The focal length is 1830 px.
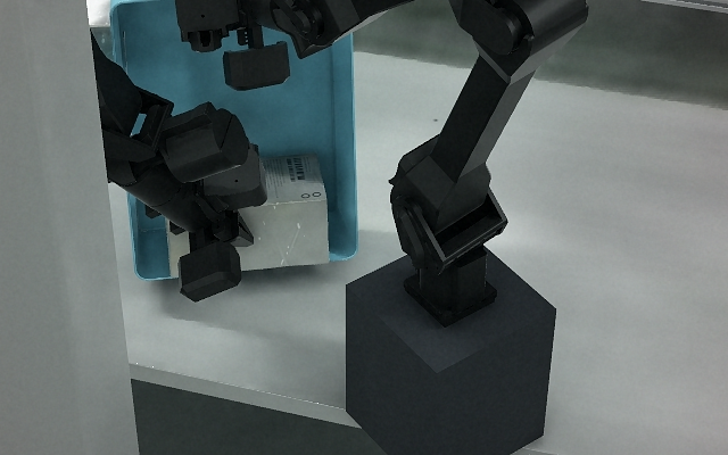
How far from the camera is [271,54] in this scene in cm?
176.8

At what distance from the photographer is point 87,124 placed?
1.423m

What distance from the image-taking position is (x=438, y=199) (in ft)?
5.212

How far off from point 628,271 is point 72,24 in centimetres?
83.4

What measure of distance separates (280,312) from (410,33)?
0.523 meters

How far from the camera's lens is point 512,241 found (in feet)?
6.642

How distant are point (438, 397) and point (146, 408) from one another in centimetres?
129.3

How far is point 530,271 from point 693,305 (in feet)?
0.583

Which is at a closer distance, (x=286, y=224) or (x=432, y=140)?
(x=432, y=140)

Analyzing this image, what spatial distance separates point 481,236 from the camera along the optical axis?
5.362 ft

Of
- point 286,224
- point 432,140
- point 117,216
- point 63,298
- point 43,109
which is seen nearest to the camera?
point 43,109

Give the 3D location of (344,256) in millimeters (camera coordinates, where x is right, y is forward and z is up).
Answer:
(-21, 1957, -31)

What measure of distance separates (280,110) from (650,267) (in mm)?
436

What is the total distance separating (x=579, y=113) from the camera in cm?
219.5

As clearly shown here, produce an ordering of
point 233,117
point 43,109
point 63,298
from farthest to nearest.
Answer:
point 233,117
point 63,298
point 43,109

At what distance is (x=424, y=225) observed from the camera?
5.273 ft

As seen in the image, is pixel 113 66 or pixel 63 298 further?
pixel 113 66

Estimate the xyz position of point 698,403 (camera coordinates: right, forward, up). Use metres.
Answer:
(0.338, 1.846, -0.177)

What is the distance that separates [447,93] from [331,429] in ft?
2.620

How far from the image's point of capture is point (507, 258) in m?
2.004

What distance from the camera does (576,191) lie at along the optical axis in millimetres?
2088

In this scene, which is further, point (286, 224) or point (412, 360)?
point (286, 224)

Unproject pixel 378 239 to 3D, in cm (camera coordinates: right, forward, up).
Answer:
(1.6, 202.6, -1.3)
